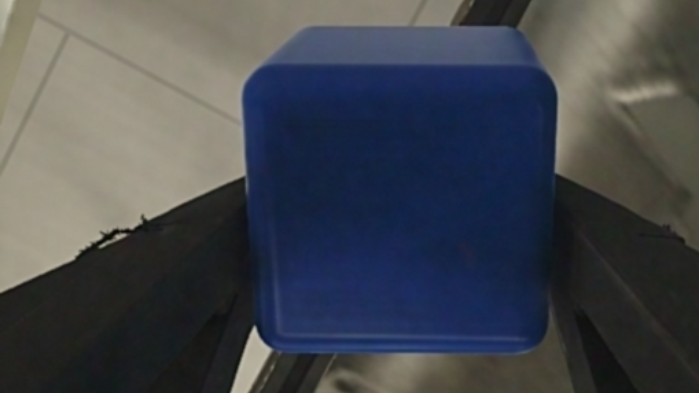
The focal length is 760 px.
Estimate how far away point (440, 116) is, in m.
0.094
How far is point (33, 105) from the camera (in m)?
1.057
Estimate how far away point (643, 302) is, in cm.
7.8
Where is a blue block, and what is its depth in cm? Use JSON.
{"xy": [352, 257], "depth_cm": 9.9}
